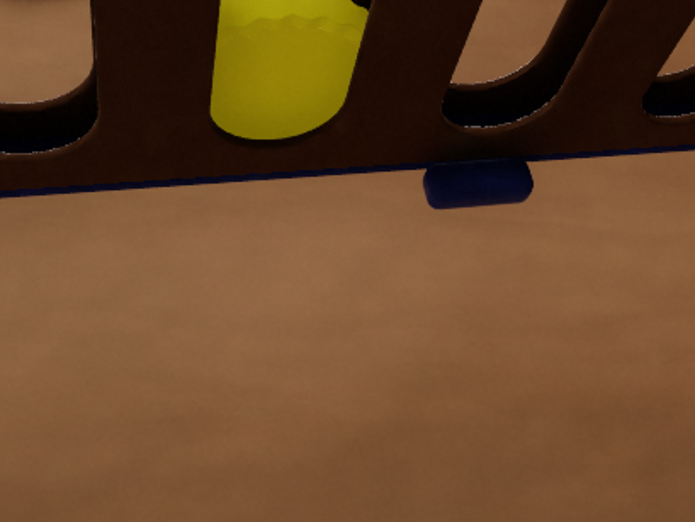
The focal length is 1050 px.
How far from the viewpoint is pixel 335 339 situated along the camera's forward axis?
0.662 feet

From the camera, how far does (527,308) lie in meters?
0.212

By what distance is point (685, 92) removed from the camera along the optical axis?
0.595 feet

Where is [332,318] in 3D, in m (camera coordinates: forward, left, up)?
(0.204, 0.003, -0.011)

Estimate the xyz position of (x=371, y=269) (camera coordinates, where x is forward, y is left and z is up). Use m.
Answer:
(0.211, -0.005, -0.002)

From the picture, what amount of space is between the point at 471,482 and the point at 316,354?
0.037m

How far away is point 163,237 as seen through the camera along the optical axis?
0.678 feet

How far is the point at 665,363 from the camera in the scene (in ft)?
0.693

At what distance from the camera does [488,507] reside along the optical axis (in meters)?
0.190

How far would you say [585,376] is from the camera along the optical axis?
0.207 metres

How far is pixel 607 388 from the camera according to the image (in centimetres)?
20.6

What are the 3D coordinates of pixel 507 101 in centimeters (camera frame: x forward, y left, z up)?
(17.3, -2.7, 2.7)

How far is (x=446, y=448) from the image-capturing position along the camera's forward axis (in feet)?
0.638

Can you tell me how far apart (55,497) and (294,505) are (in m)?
0.040
